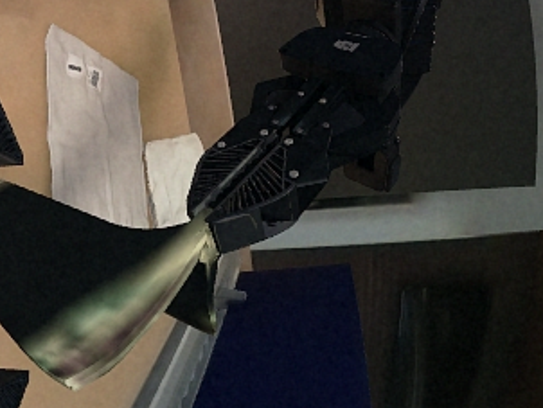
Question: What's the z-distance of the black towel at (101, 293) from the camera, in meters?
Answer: approx. 0.177m

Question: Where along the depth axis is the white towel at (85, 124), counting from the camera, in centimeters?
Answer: approx. 54.8cm

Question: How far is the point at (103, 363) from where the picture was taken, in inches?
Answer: approx. 6.1in

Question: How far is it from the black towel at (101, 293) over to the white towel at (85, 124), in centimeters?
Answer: approx. 43.9cm

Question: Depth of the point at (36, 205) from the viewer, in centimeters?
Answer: approx. 22.3cm

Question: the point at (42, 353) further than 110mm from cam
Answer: yep

